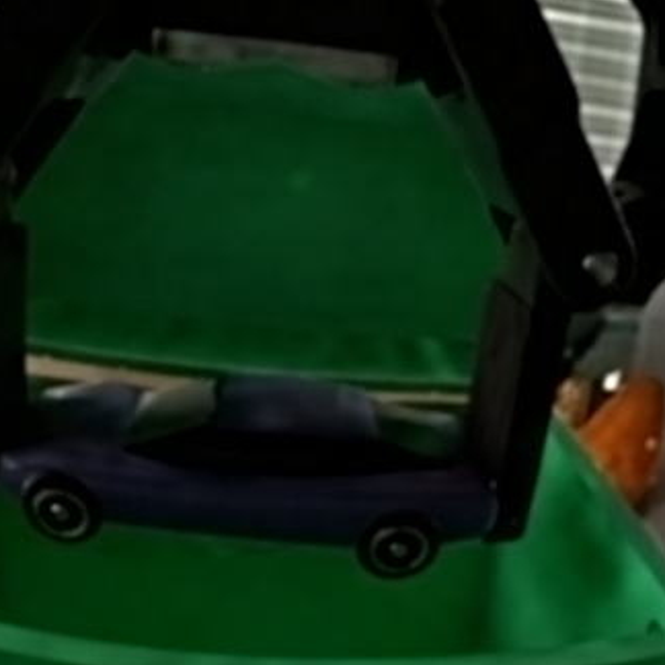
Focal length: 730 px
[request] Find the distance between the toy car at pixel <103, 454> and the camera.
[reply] Approx. 9.7 centimeters
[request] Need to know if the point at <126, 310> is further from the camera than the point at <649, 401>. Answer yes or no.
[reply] No
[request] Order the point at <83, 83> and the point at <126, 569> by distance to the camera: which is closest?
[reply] The point at <83, 83>
